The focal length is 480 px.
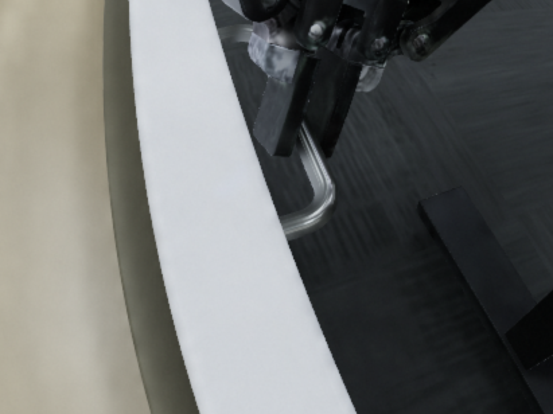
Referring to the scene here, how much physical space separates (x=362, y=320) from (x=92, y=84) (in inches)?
23.86

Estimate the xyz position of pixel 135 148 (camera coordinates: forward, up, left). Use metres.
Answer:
(0.104, 0.013, 0.032)

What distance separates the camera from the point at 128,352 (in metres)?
0.16

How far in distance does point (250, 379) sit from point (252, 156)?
33mm

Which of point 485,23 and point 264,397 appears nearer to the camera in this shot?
point 264,397

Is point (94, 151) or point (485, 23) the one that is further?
point (485, 23)

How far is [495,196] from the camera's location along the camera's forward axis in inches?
33.21

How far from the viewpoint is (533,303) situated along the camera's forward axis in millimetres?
649

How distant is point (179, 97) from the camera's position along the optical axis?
3.17 inches

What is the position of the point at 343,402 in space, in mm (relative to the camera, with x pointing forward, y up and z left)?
(52, -23, -7)

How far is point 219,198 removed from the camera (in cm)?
6.9

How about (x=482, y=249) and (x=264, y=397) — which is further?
(x=482, y=249)

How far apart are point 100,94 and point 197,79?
175 millimetres

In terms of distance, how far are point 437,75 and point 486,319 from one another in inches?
24.02

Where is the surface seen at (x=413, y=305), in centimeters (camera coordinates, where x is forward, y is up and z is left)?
(74.5, -16.3, -22.2)

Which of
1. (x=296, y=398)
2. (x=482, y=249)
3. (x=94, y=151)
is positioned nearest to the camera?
(x=296, y=398)

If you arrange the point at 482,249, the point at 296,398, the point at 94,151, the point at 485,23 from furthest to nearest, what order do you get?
the point at 485,23, the point at 482,249, the point at 94,151, the point at 296,398

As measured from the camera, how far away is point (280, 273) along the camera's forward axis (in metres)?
0.06

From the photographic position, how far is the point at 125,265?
8.9 cm

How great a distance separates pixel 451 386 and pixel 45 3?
0.71 metres

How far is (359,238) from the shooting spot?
2.685 feet

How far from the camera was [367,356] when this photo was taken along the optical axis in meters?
0.71

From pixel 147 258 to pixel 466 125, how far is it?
0.97 metres
